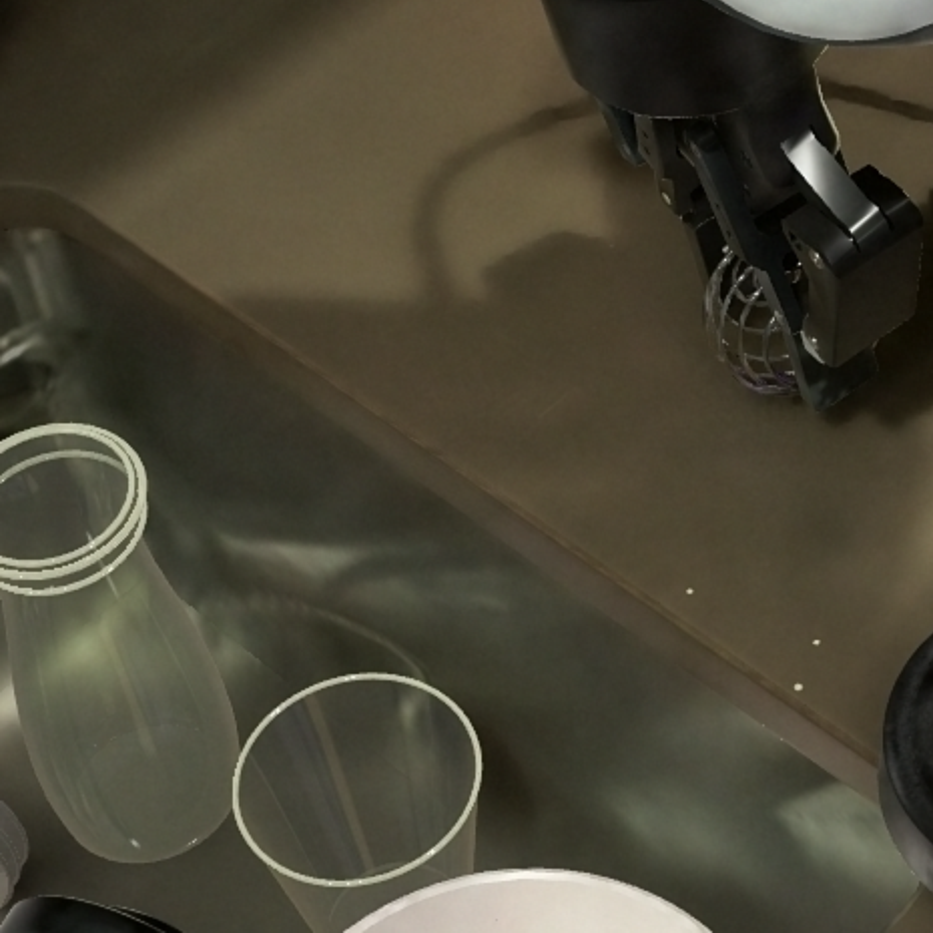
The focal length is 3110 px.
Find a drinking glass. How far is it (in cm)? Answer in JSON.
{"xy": [394, 805], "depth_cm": 98.5}
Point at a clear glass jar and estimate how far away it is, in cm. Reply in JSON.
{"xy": [79, 598], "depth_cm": 92.4}
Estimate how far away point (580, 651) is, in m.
0.891
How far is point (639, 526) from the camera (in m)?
0.844
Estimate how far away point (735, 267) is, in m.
0.869
